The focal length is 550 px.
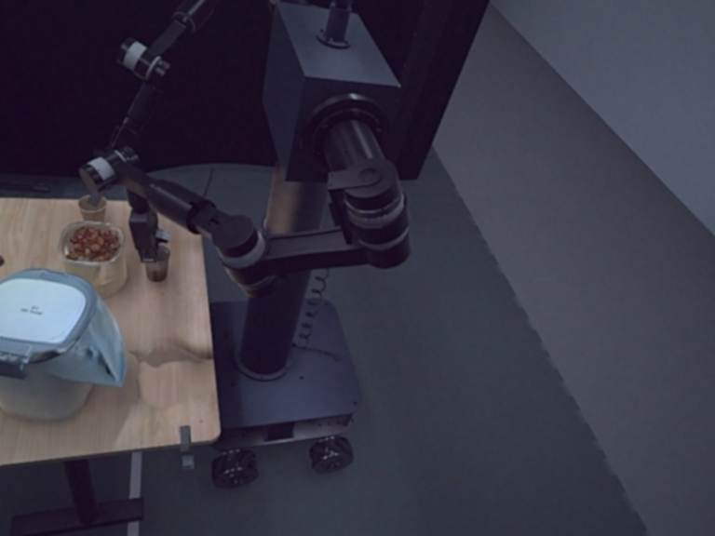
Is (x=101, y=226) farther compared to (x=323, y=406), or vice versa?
(x=323, y=406)

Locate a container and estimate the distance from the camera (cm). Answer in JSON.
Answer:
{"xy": [70, 231], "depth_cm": 136.3}

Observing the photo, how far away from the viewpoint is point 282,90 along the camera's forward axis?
108.3cm

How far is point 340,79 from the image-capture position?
95.2 cm

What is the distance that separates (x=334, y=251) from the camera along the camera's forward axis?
35.62 inches

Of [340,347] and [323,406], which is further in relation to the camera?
[340,347]

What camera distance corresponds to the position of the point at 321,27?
1.087 metres

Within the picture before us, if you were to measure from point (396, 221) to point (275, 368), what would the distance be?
3.320 feet

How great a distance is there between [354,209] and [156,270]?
2.563 feet

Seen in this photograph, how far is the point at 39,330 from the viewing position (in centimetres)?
100.2

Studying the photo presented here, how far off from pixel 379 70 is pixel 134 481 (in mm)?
1406

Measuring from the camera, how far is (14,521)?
1488mm

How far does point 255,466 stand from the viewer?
65.70 inches

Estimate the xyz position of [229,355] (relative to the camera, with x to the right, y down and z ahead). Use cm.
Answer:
(-41.0, 27.9, 175.3)

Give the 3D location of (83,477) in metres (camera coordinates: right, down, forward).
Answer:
(-0.667, 0.511, 1.332)

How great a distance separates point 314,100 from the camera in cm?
96.6

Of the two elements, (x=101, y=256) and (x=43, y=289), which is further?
(x=101, y=256)

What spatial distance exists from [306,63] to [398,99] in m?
1.387
